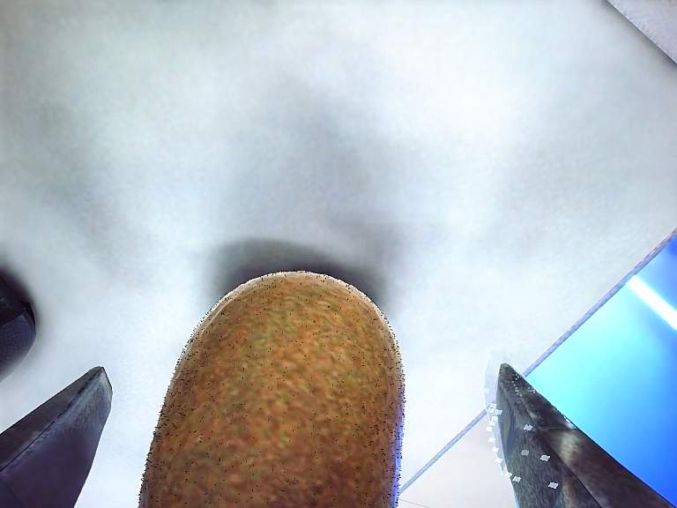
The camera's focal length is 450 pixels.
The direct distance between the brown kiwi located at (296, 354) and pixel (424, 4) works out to 6.7 centimetres.
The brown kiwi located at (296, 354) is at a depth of 7.9 centimetres.
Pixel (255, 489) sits 6.7 centimetres from the camera.
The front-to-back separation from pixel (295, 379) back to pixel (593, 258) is 3.6 centimetres.
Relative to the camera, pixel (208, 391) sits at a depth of 7.7 centimetres.
